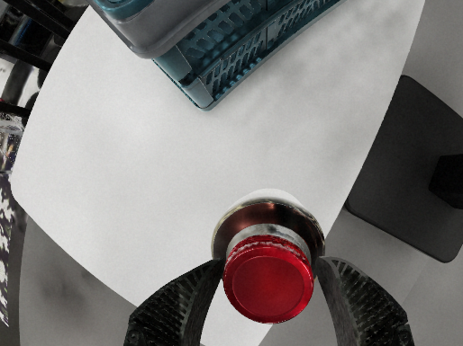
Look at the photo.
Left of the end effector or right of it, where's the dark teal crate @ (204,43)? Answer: Left.
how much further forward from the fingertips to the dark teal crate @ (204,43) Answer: About 319 mm.
